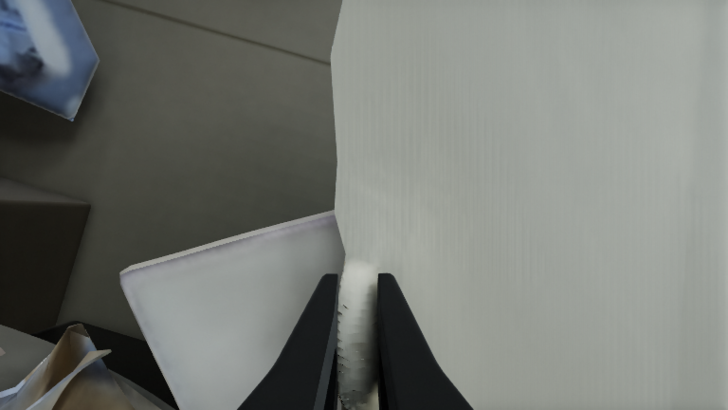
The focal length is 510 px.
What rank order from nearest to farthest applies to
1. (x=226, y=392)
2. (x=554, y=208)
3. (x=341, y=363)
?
(x=341, y=363) < (x=554, y=208) < (x=226, y=392)

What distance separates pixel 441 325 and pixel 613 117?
0.225ft

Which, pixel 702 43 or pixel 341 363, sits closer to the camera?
pixel 341 363

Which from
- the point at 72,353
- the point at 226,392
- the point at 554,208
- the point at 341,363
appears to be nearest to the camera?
the point at 341,363

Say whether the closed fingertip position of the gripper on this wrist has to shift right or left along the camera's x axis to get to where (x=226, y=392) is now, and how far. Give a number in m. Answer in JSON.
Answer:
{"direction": "left", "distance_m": 0.040}

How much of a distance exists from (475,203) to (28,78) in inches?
28.76

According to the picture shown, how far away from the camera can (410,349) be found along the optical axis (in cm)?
8.3

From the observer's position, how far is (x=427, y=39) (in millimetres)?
119

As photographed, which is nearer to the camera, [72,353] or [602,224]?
[602,224]

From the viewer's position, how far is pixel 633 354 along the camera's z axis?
137 mm

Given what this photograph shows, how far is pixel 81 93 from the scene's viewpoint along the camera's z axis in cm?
73.7

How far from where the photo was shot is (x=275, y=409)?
70 millimetres

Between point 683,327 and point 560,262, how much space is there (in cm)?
4.3

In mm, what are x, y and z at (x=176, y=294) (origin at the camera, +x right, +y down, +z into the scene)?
(-55, 26, 151)

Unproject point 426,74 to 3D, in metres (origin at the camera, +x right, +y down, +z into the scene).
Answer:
(0.014, -0.030, 0.119)

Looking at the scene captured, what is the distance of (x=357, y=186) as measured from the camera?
0.389 ft

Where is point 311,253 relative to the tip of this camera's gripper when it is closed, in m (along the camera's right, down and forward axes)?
(-0.014, -0.005, 0.033)

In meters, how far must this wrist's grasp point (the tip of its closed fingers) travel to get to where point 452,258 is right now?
0.03

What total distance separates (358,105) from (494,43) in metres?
0.04

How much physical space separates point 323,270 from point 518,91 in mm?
72

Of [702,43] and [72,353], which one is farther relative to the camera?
[72,353]

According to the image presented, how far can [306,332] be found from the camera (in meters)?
0.09

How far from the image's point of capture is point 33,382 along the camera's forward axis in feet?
0.69

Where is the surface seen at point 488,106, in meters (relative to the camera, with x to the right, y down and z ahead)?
(0.030, -0.024, 0.123)

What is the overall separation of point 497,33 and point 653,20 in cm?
4.4

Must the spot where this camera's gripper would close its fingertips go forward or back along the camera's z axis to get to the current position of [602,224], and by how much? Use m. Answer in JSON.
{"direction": "forward", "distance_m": 0.018}

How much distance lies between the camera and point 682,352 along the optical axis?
14.0 centimetres
